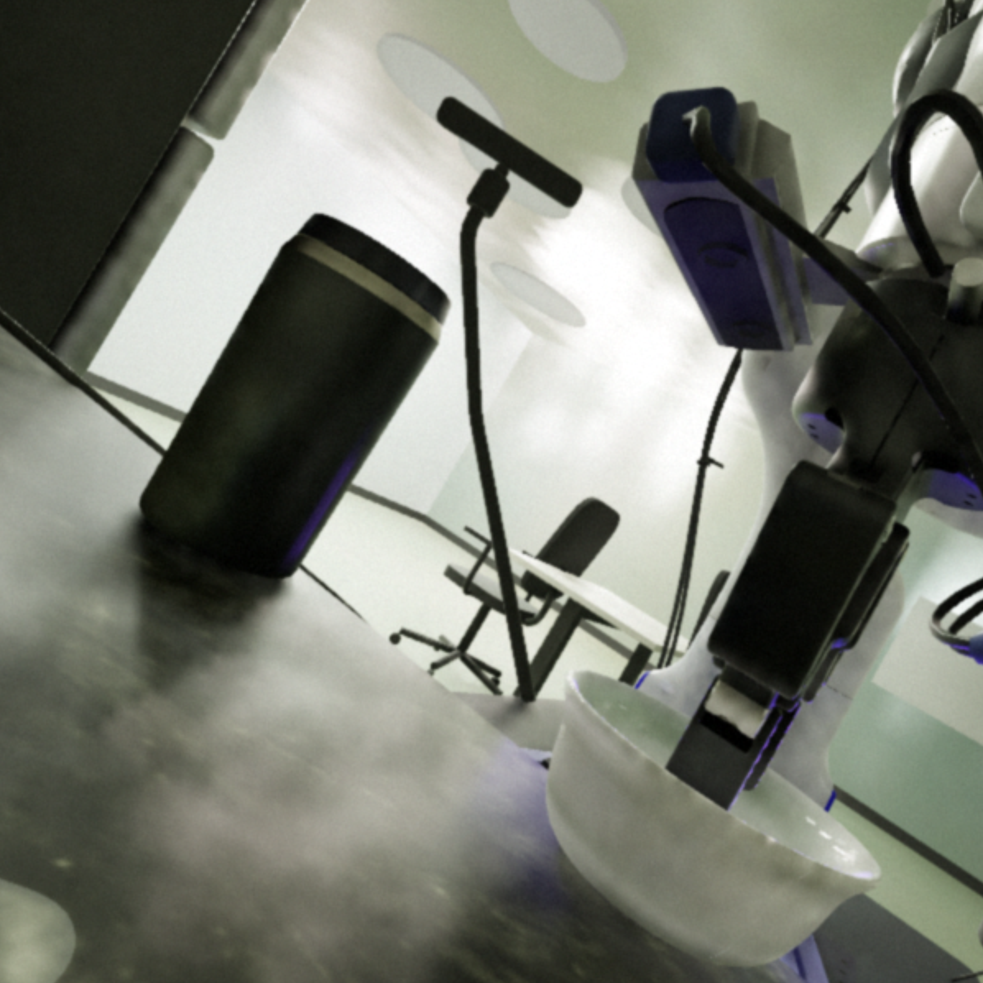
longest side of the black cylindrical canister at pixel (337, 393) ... 14.5 cm
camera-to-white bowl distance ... 21.6 cm
